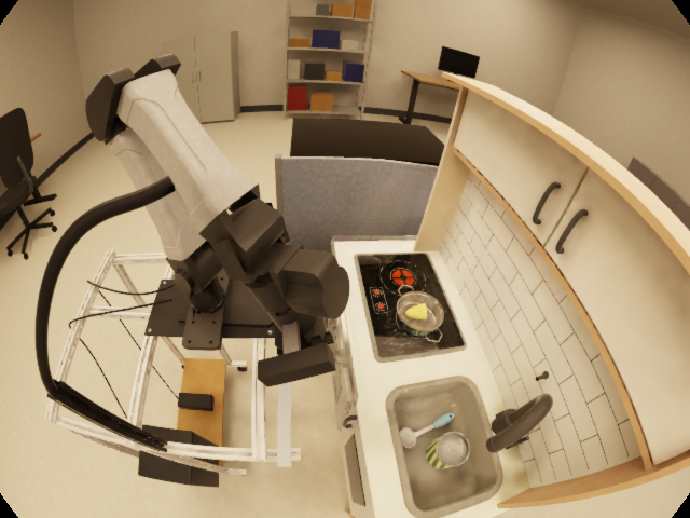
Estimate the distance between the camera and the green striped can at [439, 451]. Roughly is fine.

40 cm

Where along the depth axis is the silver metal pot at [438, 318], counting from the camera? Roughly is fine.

55 cm

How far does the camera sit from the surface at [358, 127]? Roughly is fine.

97 cm

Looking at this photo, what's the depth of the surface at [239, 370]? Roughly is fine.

109 cm

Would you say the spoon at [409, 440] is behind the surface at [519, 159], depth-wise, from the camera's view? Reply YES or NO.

YES

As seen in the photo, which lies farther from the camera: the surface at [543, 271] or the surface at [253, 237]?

The surface at [543, 271]

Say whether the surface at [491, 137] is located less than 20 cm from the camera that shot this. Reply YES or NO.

NO

